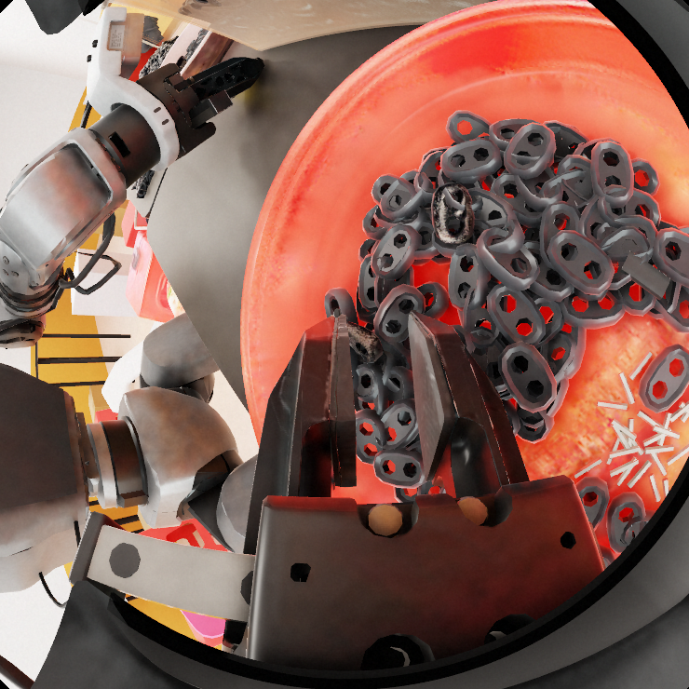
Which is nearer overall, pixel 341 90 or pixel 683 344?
pixel 683 344

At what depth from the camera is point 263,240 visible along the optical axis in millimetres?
136

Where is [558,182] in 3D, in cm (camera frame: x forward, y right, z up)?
(7.7, 6.4, 4.9)

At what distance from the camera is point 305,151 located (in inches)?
4.84

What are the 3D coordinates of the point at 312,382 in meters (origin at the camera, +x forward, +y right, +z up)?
(0.066, -0.006, -0.008)

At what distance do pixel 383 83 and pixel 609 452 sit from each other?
15.4 cm

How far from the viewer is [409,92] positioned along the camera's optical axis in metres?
0.105

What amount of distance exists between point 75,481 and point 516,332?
27.9cm

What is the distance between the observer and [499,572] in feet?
0.074

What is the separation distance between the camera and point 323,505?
3.0 cm

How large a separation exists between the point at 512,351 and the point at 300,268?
3.70 inches

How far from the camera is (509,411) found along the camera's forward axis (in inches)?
3.58

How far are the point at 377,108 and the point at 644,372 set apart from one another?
0.135 metres

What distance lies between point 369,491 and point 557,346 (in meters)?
0.091

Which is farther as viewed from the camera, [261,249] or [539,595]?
[261,249]

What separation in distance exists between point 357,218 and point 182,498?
27.6 cm

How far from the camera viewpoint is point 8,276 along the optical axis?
13.7 centimetres

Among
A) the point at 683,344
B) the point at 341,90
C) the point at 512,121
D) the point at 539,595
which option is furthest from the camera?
the point at 341,90

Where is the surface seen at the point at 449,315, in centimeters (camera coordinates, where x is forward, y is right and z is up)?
(11.1, 3.6, 1.0)

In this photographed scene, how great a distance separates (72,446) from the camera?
19.2cm

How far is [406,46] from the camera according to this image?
0.295ft

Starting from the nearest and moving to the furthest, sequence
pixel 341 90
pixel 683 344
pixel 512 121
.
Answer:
1. pixel 683 344
2. pixel 512 121
3. pixel 341 90
